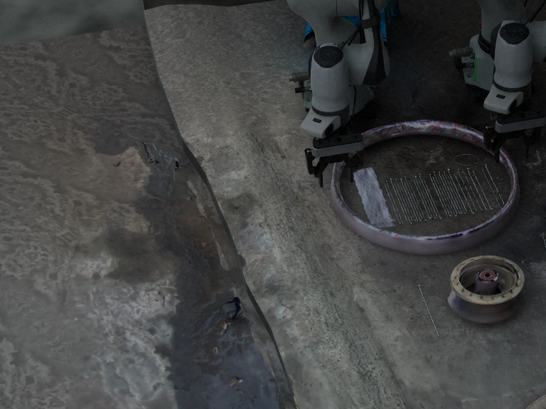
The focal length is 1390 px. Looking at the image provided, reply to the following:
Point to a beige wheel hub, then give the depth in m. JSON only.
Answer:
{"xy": [478, 282], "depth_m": 3.087}

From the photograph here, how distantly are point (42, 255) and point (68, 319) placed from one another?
9.21 inches

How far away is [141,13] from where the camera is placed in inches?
166.64

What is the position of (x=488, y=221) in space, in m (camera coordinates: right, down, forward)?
(0.506, 0.041, 3.272)

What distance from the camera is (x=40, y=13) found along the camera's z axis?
426.2 centimetres

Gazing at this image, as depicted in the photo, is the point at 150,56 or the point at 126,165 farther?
the point at 150,56

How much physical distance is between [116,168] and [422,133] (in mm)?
797

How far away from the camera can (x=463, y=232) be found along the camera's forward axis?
324.8cm

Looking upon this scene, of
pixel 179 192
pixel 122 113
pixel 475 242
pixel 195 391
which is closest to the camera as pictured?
pixel 195 391

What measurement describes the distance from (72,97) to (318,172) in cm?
86.6

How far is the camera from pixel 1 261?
335.5 centimetres

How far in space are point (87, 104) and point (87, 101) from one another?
0.056 feet

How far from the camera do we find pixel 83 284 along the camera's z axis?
3.29m

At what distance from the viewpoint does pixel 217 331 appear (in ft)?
10.31

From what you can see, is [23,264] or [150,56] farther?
[150,56]

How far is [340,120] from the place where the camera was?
10.588 ft

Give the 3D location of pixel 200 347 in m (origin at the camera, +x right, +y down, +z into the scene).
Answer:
(-0.161, 0.320, 3.112)

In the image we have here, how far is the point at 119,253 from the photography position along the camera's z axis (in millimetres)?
3362
